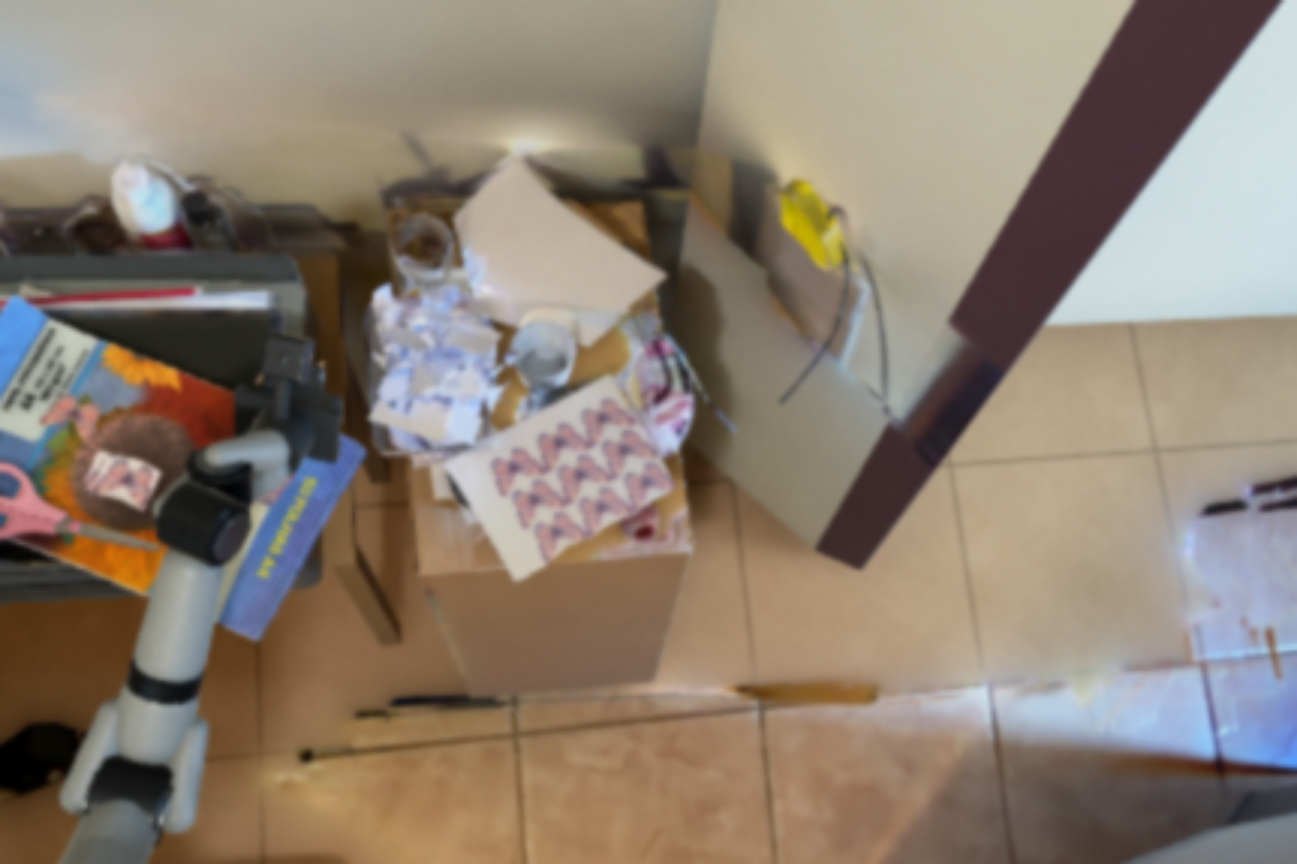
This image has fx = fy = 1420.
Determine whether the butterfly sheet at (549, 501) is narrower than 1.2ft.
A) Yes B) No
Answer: A
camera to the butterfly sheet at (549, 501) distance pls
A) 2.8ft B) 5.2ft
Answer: B
